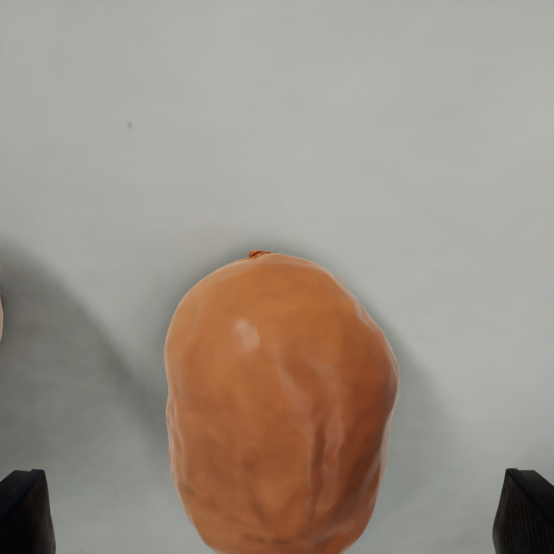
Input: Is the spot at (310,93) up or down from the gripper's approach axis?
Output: up
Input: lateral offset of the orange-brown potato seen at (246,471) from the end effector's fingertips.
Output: left 0.6 cm
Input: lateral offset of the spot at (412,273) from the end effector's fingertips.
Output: right 4.3 cm
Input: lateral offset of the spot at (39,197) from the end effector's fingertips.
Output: left 6.6 cm
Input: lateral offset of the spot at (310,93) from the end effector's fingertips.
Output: right 1.0 cm
